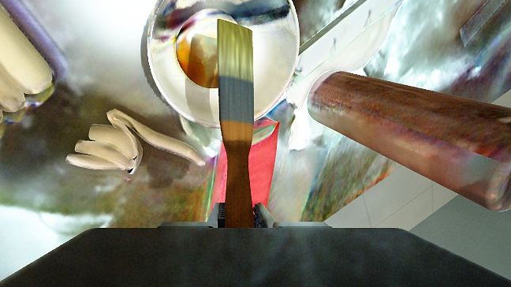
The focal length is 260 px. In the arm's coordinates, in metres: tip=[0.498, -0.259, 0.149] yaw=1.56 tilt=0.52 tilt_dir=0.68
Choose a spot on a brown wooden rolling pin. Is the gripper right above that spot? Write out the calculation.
Brown wooden rolling pin: pixel (492, 157)
Where the gripper would land: (185, 131)
Gap right in the image ~ 0.181 m
Gap up in the image ~ 0.039 m, after correcting for the viewing angle (in raw pixels, the point is below the landing spot)
Image right, in the arm's axes = (cos(yaw), sin(yaw)) = (cos(1.56), sin(1.56)) = (0.011, 1.000)
Image up, in the arm's axes = (-sin(yaw), cos(yaw)) = (-1.000, 0.011)
Move = gap right * image right + gap up * image up = 0.181 * (0.011, 1.000) + 0.039 * (-1.000, 0.011) = (-0.037, 0.181) m
Goal = tip + move = (0.498, -0.259) + (-0.037, 0.181) = (0.461, -0.078) m
Length of the move = sqrt((-0.037)**2 + 0.181**2) = 0.185 m
Lined up (within 0.02 m)? 0.185 >= 0.02, so no
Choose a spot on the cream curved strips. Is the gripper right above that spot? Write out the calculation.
Cream curved strips: pixel (113, 147)
Where the gripper would land: (185, 131)
Gap right in the image ~ -0.089 m
Gap up in the image ~ -0.002 m
Image right, in the arm's axes = (cos(yaw), sin(yaw)) = (cos(1.56), sin(1.56)) = (0.011, 1.000)
Image up, in the arm's axes = (-sin(yaw), cos(yaw)) = (-1.000, 0.011)
Move = gap right * image right + gap up * image up = -0.089 * (0.011, 1.000) + (-0.002) * (-1.000, 0.011) = (0.001, -0.089) m
Goal = tip + move = (0.498, -0.259) + (0.001, -0.089) = (0.499, -0.348) m
Length of the move = sqrt(0.001**2 + (-0.089)**2) = 0.089 m
Lined up (within 0.02 m)? 0.089 >= 0.02, so no
